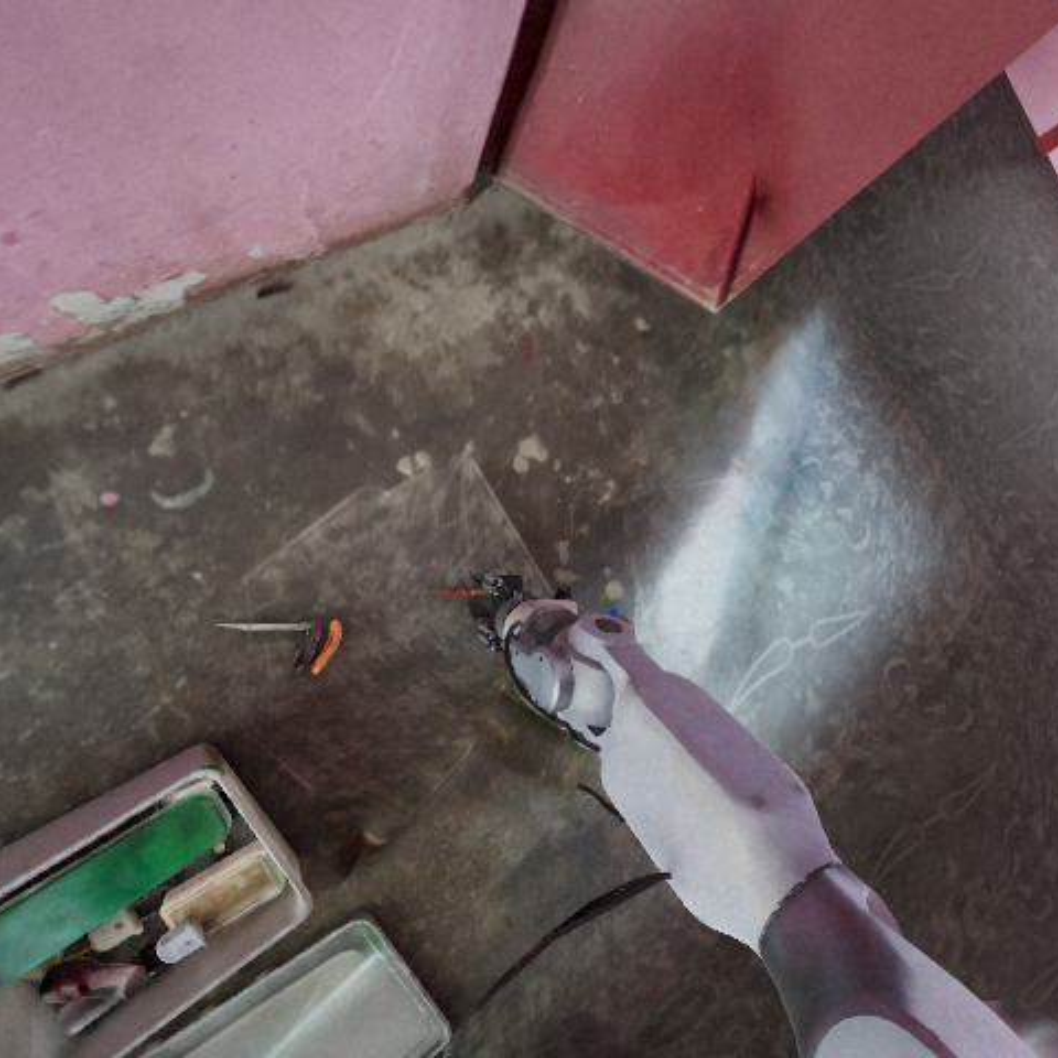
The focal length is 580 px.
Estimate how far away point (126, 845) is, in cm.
56.6
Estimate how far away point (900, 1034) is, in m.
0.24
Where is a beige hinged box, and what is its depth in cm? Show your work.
Location: (245, 871)
Edges: (205, 868), (238, 919)
Apparent size = sqrt((238 - 205)^2 + (919 - 868)^2) = 61 px
Actual size ≈ 6.4 cm
Depth = focal length * actual size / apparent size = 580 * 6.4 / 61 = 60.9 cm
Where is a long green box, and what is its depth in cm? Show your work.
Location: (175, 829)
Edges: (80, 857), (117, 912)
Apparent size = sqrt((117 - 80)^2 + (912 - 857)^2) = 66 px
Actual size ≈ 6.3 cm
Depth = focal length * actual size / apparent size = 580 * 6.3 / 66 = 55.4 cm
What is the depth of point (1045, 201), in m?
1.55
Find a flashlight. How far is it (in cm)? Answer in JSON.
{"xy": [111, 984], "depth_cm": 55.2}
